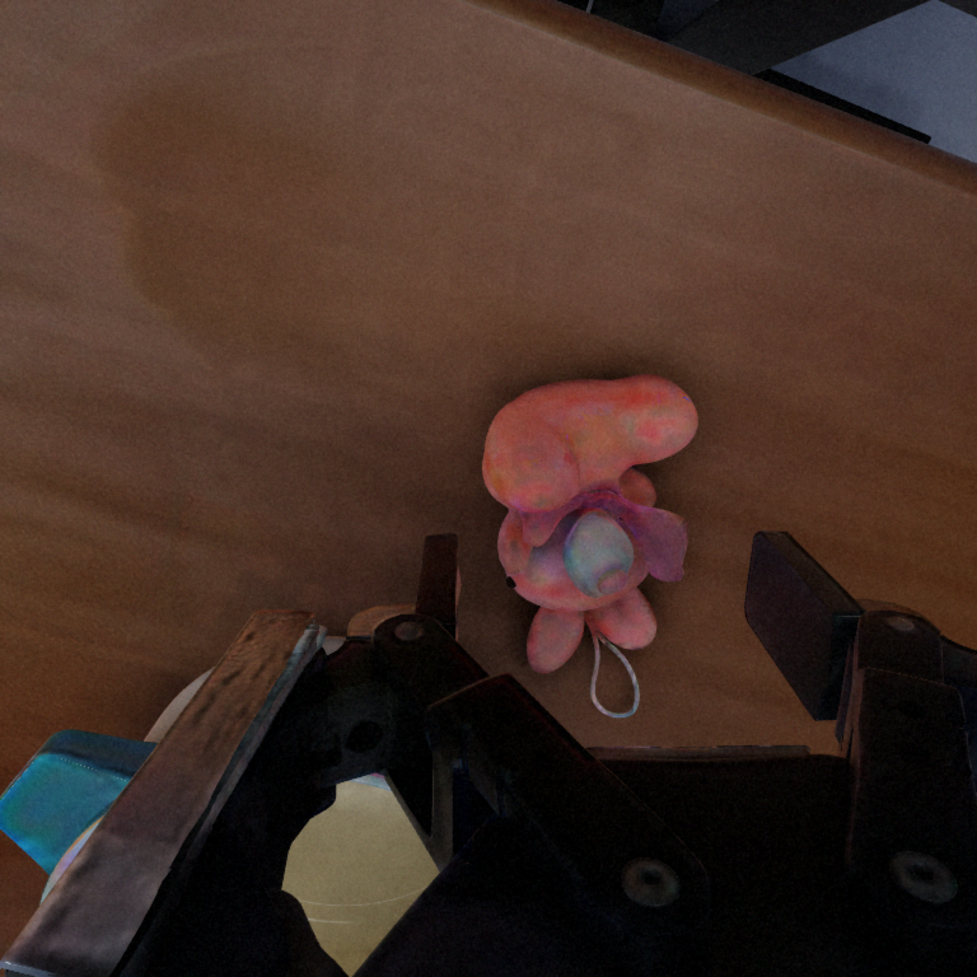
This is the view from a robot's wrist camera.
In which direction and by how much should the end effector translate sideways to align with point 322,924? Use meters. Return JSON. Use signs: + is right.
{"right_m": -0.080}
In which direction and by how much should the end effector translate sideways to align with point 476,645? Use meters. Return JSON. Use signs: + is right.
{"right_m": -0.028}
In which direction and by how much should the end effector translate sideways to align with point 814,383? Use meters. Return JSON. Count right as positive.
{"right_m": 0.060}
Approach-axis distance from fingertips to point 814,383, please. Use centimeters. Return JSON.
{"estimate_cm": 3.6}
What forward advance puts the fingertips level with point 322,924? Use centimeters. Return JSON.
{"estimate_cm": 2.9}
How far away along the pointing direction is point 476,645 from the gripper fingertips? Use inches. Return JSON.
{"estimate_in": 1.4}
